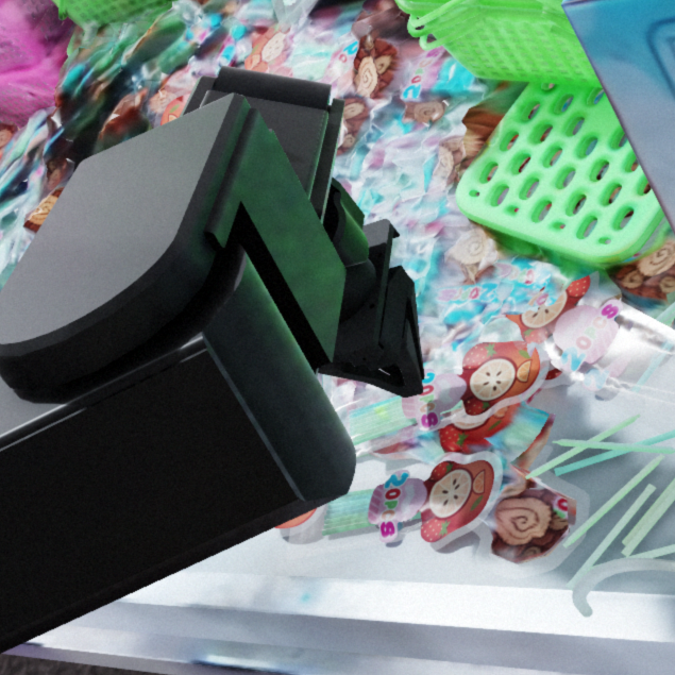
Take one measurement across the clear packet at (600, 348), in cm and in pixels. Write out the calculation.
Actual size ≈ 5.8 cm
Endpoints: (579, 383), (628, 305)
Size in pixels = √((628 − 579)² + (383 − 305)²) = 92 px
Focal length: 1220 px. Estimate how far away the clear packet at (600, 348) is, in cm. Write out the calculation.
Distance from the camera = focal length × actual size ÷ size in pixels = 1220 × 5.8 ÷ 92 = 76.9 cm
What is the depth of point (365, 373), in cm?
77.3
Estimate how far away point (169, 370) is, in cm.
36.6
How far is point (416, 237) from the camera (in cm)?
87.8
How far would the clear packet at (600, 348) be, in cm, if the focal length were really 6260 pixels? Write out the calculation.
Distance from the camera = focal length × actual size ÷ size in pixels = 6260 × 5.8 ÷ 92 = 394.7 cm
